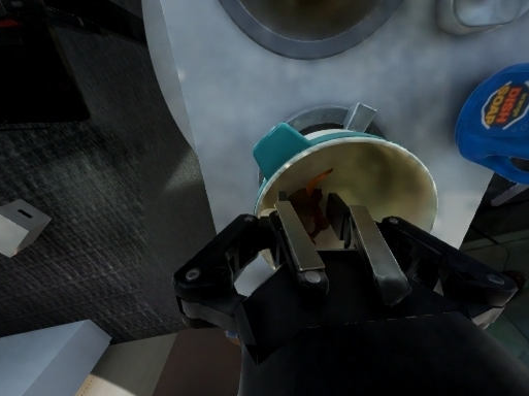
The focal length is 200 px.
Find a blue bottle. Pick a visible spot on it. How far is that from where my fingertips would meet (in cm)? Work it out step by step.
Where the fingertips would meet: pixel (307, 202), depth ≈ 17.2 cm
Blue bottle: pixel (496, 120), depth ≈ 15.0 cm
Ahead = object depth − fingertip depth = 15.0 − 17.2 = -2.2 cm
Right of the fingertips ≈ 13.6 cm
Down from the fingertips ≈ -6.0 cm
Distance = √(ahead² + right² + down²) = √((-2.2)² + 13.6² + (-6.0)²) = 15.0 cm
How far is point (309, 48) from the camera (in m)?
0.162
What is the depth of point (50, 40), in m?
0.411
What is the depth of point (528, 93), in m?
0.133
